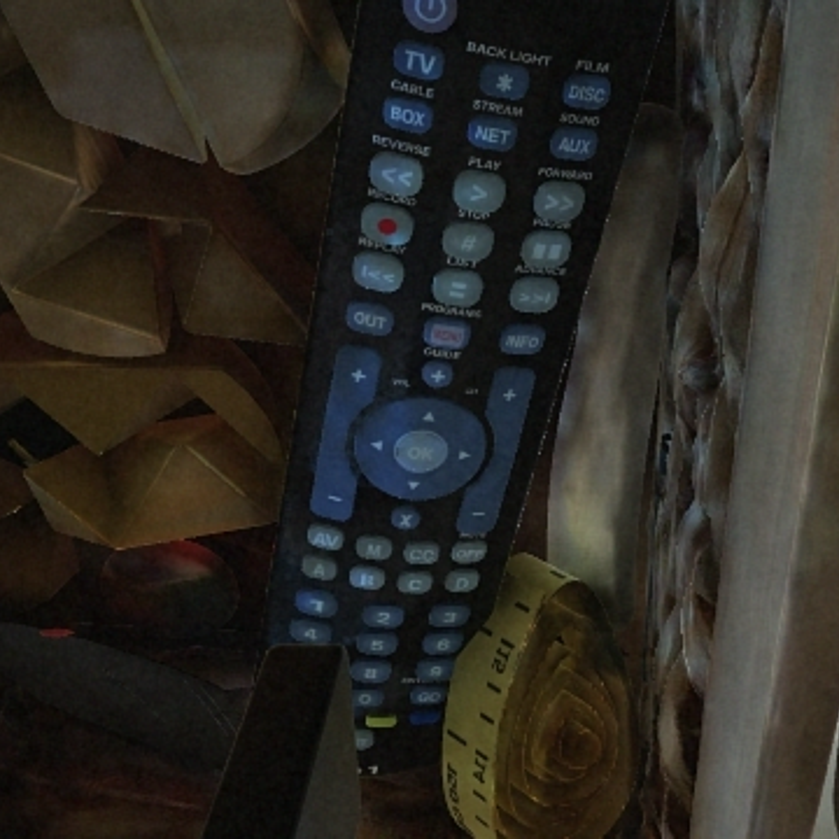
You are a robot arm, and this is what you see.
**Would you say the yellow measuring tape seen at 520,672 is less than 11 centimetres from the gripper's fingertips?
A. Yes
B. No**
B. No

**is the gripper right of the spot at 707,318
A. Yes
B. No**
B. No

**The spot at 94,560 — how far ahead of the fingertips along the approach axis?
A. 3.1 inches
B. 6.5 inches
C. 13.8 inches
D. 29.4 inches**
B. 6.5 inches

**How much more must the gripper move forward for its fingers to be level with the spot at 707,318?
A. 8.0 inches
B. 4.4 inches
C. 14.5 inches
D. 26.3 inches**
B. 4.4 inches

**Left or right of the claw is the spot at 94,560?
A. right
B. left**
B. left

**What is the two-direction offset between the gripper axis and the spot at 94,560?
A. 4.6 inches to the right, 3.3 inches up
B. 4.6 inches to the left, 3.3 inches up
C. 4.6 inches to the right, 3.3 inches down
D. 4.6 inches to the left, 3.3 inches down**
D. 4.6 inches to the left, 3.3 inches down

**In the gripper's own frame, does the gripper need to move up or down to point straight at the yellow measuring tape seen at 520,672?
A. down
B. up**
A. down

